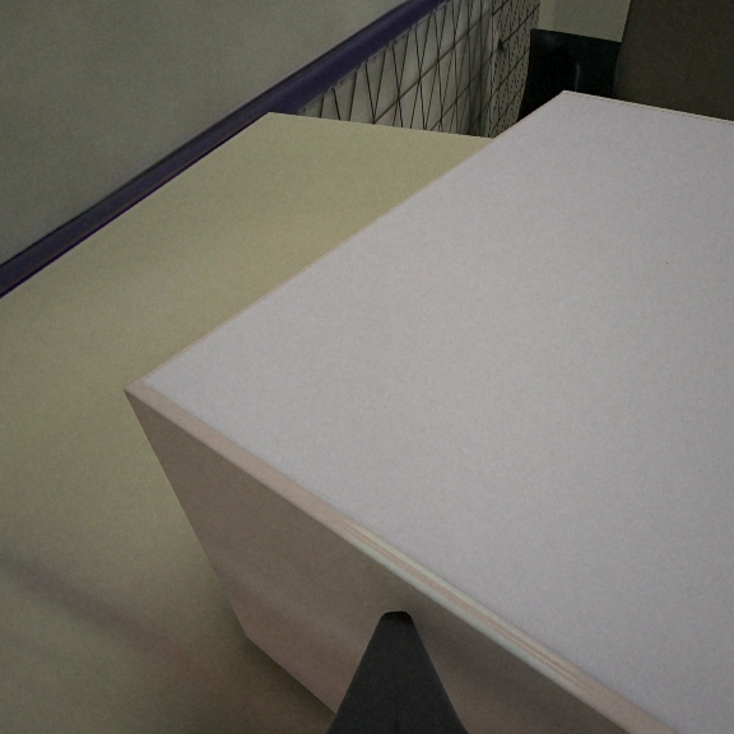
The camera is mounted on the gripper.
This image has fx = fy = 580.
[request] From the jaws, how far left or right is point column 604, row 182? Tell me briefly.
[reply] From here, 7.0 cm to the right.
[request] Tell me the gap between the fingertips and point column 314, row 363. Tell me briefly.
[reply] I'd put it at 5.9 cm.
[request] How far ahead of the fingertips, along the approach axis, is point column 625, row 366? Tell me briefly.
[reply] 3.9 cm forward.
[request] left or right of the gripper, point column 625, row 366? Tell me briefly.
[reply] It's right for point column 625, row 366.
[request] Up or down from the gripper's aim in the wrist cam: how far to point column 604, row 182? Tell me briefly.
[reply] You need 7.2 cm up.
[request] What's the approach-axis offset to point column 604, row 182 from the fingertips? Tell me briefly.
[reply] Close to 11.9 cm.
[request] Say whether I should move up or down, in my camera's view, to point at point column 625, row 366. Tell me briefly.
[reply] Up, in its own frame.
